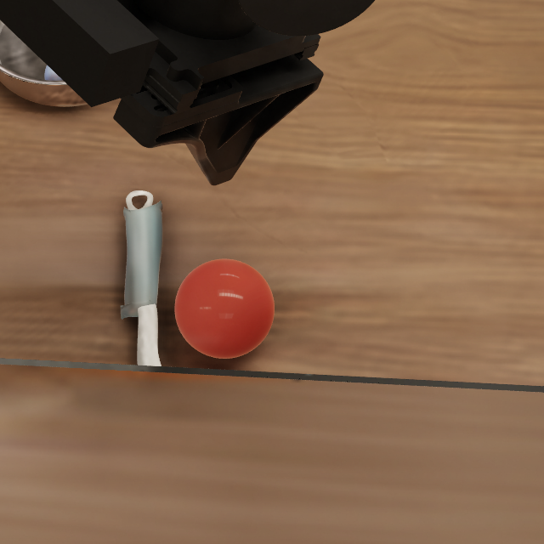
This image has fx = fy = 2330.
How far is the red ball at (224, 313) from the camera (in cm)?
105.9
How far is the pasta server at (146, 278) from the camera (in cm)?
113.0
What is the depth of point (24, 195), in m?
1.138
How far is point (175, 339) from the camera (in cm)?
108.7
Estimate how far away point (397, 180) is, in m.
1.130
